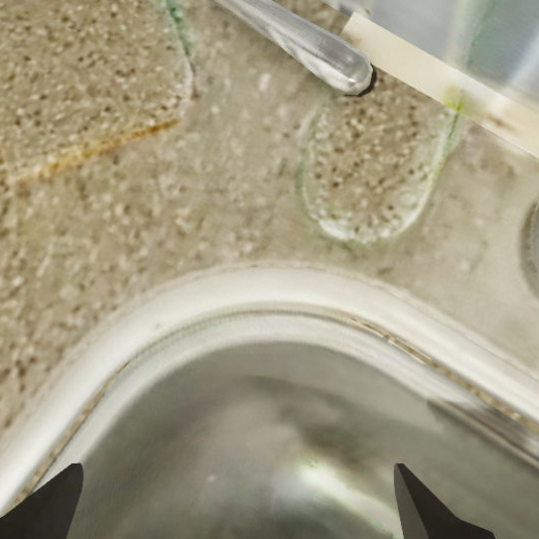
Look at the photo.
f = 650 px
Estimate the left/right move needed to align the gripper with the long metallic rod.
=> Right by 2.1 centimeters.
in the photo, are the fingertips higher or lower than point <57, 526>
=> Higher.
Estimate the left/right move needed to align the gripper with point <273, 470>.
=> Right by 0.7 centimeters.
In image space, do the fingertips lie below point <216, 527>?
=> No.
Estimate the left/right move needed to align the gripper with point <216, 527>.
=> Left by 2.5 centimeters.
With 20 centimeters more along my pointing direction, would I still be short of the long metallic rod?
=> No.
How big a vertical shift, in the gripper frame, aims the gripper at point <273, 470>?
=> Down by 12.0 centimeters.
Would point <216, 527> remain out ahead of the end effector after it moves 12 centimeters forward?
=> Yes.
